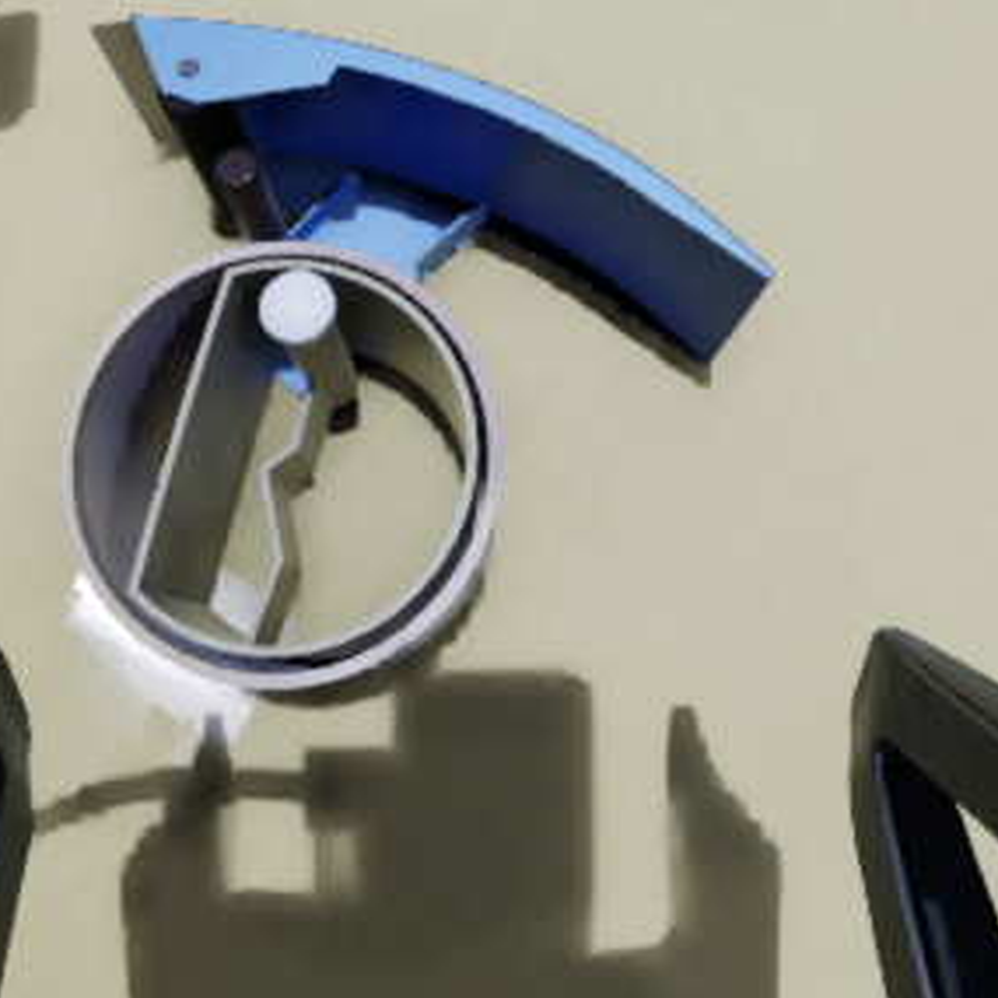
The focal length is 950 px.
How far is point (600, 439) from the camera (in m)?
0.21
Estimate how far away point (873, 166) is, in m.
0.23
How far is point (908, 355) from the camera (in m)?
0.22
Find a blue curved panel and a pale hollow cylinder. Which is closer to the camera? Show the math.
Blue curved panel: pixel (341, 166), depth ≈ 23.1 cm
Pale hollow cylinder: pixel (110, 446), depth ≈ 18.4 cm
Depths: 18.4 < 23.1
Closer to the camera: pale hollow cylinder
